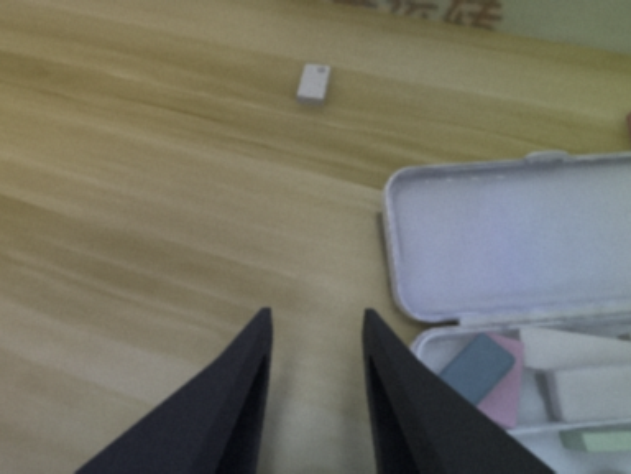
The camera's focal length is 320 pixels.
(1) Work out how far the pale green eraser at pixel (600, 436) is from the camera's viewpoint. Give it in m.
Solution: 0.147 m.
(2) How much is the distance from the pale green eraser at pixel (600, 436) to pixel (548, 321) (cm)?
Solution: 5.5 cm.
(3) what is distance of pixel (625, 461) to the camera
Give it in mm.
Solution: 156 mm.
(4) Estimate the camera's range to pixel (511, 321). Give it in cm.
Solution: 17.8 cm.
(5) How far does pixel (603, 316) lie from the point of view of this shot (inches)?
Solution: 7.1 in.
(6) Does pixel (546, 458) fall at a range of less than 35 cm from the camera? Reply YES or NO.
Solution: YES.
